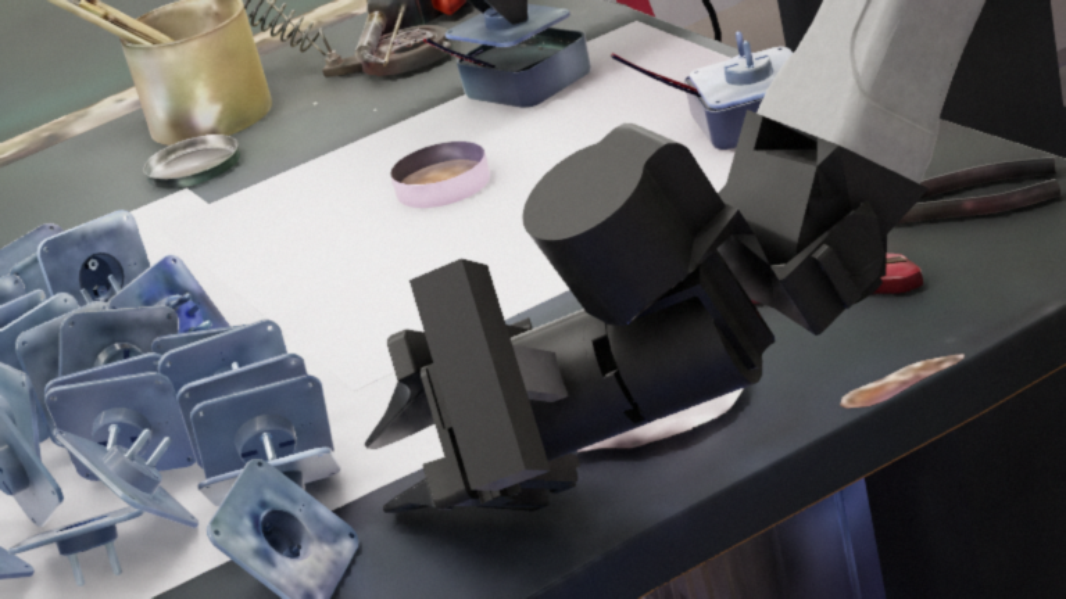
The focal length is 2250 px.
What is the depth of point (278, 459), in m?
1.054
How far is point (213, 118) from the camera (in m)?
1.549
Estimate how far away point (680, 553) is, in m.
1.029
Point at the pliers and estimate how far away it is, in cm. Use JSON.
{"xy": [961, 204], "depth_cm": 120.7}
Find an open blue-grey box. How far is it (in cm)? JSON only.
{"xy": [530, 67], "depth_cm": 147.8}
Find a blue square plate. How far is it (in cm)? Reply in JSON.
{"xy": [318, 461], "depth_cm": 107.1}
